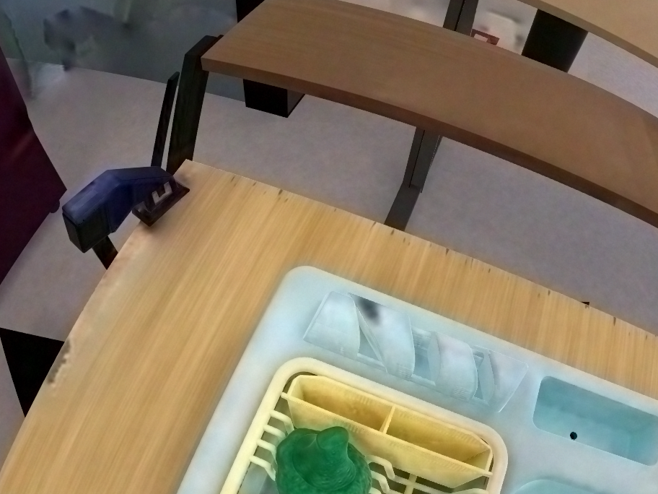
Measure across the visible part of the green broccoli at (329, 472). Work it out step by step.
Physical size: about 4.8 cm
Edges: (274, 475), (370, 470)
Apparent size = sqrt((370 - 274)^2 + (475 - 470)^2) = 96 px
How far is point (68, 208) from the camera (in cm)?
30.0
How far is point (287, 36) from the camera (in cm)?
38.8
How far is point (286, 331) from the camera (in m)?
0.262
